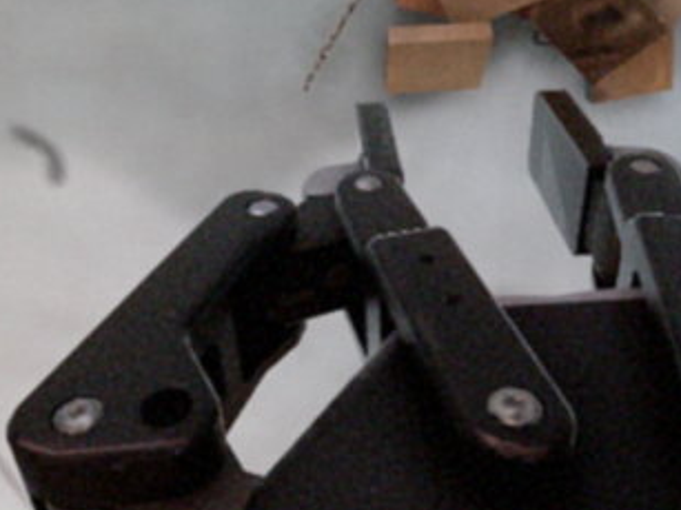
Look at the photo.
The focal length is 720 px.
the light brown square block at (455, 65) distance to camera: 0.199m
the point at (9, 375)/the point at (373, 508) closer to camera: The point at (373, 508)
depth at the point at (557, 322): 0.097m
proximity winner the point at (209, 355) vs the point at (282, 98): The point at (209, 355)
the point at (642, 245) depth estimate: 0.101m
